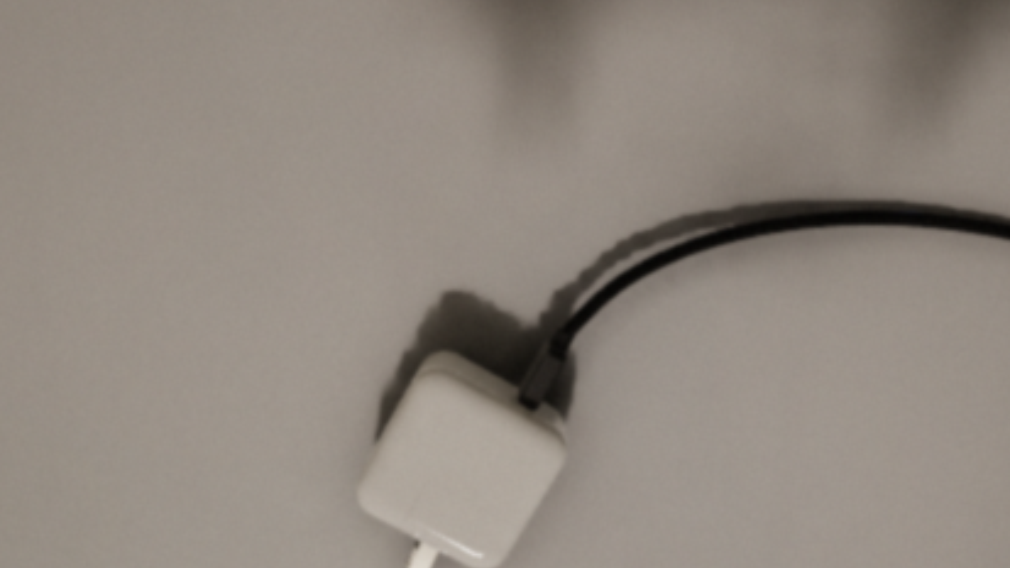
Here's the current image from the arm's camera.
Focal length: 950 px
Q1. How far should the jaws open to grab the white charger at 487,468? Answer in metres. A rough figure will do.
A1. 0.04

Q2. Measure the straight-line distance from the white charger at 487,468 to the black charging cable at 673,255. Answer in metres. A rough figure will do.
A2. 0.07

